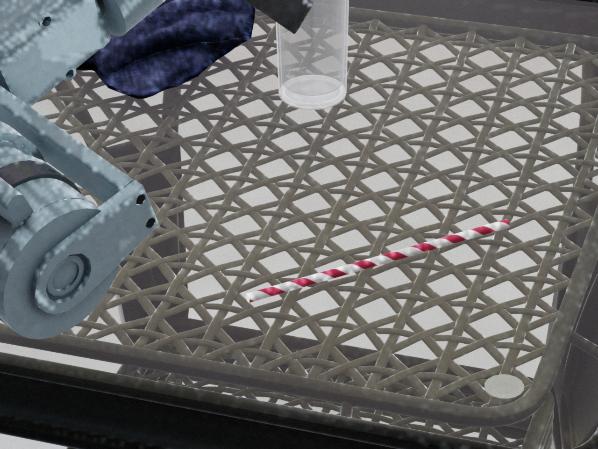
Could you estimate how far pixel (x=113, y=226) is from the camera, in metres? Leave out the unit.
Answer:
0.86
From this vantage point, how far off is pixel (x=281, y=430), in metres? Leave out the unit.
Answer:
1.25
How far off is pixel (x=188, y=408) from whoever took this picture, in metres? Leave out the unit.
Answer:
1.26
